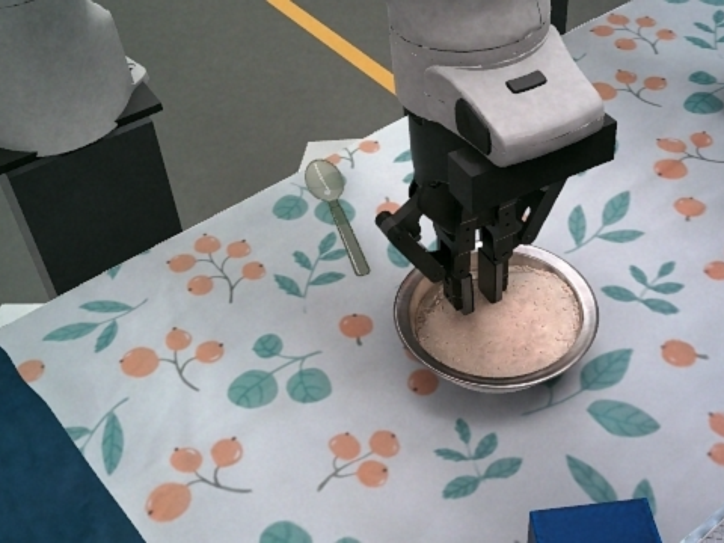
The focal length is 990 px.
- Depth order question: does the metal bowl at [408, 320] come after the point at [417, 94] going away from the camera? Write 1 for yes and 0 for no.
- 1
- whether the point at [628, 297] is farther from the viewer than the point at [426, 189]
Write 1 for yes and 0 for no.
- 1
- In this image, is the point at [89, 257] over 90 inches away from the camera? Write 1 for yes and 0 for no.
- 0
- how far away is the point at [104, 460] from the camera in this shot
Measure in inches. A rough figure will do. Spell it out.
- twenty-five inches
